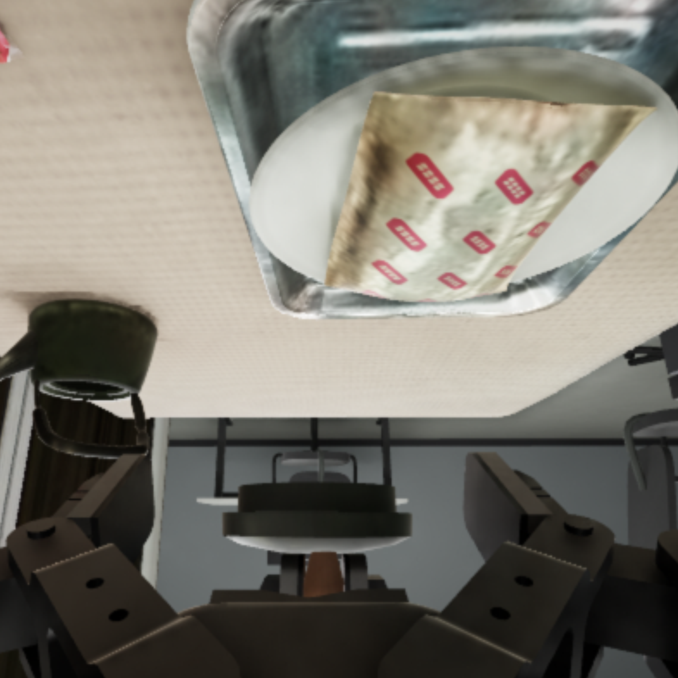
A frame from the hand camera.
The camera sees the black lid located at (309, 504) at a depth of 152 mm.
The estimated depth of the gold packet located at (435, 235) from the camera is 237 mm.
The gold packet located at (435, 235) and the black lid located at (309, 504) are 135 mm apart.
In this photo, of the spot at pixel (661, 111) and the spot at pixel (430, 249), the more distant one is the spot at pixel (430, 249).
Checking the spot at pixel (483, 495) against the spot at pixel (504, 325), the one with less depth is the spot at pixel (483, 495).
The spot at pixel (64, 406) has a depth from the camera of 963 mm.
